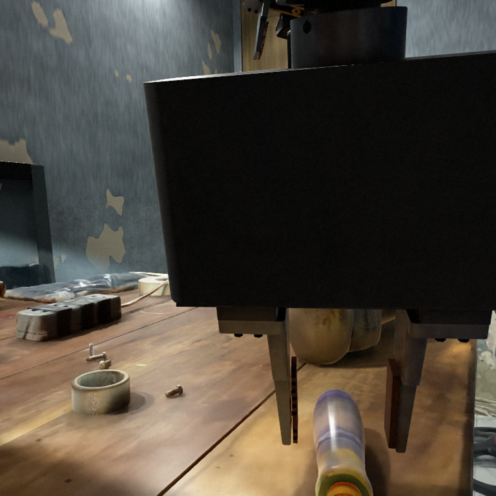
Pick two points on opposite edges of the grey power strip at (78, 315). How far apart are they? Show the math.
True size ≈ 12.6 cm
Edges: (16, 329), (121, 306)
Apparent size = √((121 - 16)² + (329 - 306)²) = 107 px
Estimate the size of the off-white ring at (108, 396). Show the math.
True size ≈ 3.9 cm
Edges: (71, 393), (130, 390)
Apparent size = √((130 - 71)² + (393 - 390)²) = 59 px
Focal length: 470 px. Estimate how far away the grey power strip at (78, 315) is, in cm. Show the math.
Distance = focal length · true size / apparent size = 470 · 12.6 / 107 = 55.3 cm
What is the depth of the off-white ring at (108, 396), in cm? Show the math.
Distance = focal length · true size / apparent size = 470 · 3.9 / 59 = 31.1 cm
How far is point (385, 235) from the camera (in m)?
0.16
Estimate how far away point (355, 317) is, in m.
0.41
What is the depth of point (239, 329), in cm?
18.8
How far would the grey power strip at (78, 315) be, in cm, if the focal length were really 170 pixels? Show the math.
Distance = focal length · true size / apparent size = 170 · 12.6 / 107 = 20.0 cm
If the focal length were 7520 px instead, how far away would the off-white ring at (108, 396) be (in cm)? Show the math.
Distance = focal length · true size / apparent size = 7520 · 3.9 / 59 = 497.1 cm
